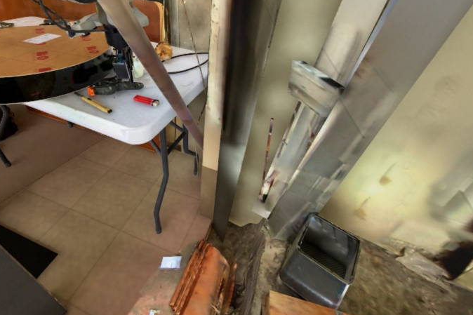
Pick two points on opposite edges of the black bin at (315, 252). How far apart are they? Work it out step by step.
Physical span ≈ 24.5 cm
Edges: (302, 297), (341, 228)
Apparent span = √((341 − 302)² + (297 − 228)²) = 79 px
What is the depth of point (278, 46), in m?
0.653
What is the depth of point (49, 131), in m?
1.599
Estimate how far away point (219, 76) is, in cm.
69.3
